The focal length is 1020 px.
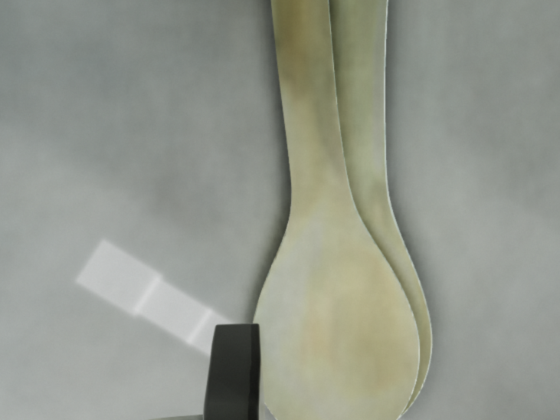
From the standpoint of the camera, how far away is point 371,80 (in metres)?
0.204

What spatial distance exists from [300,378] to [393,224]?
3.9cm

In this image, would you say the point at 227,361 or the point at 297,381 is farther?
the point at 297,381

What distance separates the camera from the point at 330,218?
209 millimetres

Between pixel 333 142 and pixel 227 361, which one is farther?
pixel 333 142

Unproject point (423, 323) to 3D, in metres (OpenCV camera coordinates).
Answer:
(0.030, 0.024, 0.216)

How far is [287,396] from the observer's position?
21.8 cm

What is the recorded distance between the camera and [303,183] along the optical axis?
0.206 m

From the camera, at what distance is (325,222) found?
0.210m

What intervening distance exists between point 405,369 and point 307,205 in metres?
0.041

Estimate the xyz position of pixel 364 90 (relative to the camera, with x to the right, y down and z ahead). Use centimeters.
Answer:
(1.7, -2.4, 20.4)

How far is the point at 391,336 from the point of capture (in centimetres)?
21.7

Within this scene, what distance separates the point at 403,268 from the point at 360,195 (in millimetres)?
19

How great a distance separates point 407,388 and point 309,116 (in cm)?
6.0

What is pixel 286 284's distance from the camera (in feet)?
0.711

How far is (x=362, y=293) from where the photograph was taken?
8.58 inches
